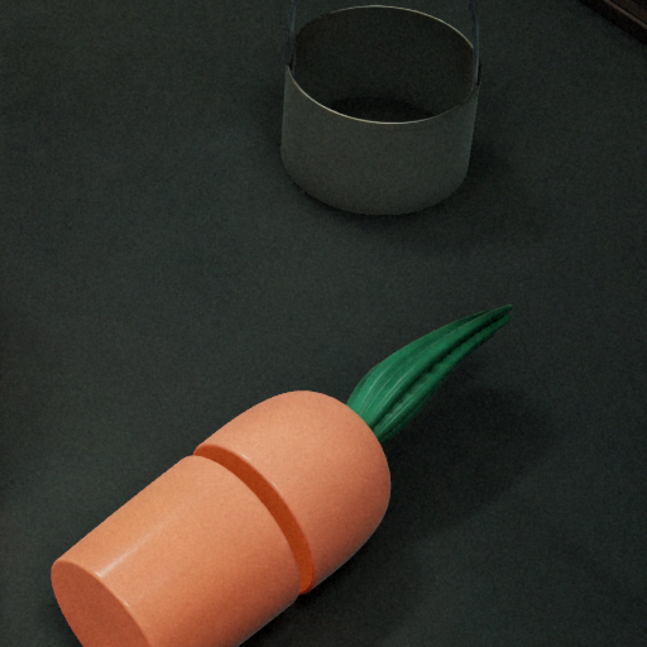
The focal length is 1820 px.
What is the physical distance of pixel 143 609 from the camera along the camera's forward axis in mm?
372

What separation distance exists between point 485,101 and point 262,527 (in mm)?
211

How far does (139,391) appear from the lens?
1.509 feet

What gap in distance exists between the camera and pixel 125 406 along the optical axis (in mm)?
456

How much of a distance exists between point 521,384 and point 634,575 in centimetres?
6.5

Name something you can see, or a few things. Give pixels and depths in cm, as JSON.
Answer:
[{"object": "orange carrot", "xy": [340, 451], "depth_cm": 40.2}]

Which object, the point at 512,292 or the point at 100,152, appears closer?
the point at 512,292

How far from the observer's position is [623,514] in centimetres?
44.0

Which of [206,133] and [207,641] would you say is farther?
[206,133]

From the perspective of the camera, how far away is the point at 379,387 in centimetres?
42.6

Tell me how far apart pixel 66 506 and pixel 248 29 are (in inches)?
7.93

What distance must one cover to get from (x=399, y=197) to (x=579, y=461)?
0.325 ft

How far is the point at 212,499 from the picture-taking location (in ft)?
1.271

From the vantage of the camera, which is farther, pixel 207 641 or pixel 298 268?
pixel 298 268

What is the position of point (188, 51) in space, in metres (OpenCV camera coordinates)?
(-0.042, -0.085, 0.565)

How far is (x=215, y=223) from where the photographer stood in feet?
1.667

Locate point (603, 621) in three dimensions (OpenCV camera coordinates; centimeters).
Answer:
(6.4, 6.8, 41.7)

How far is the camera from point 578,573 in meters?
0.426
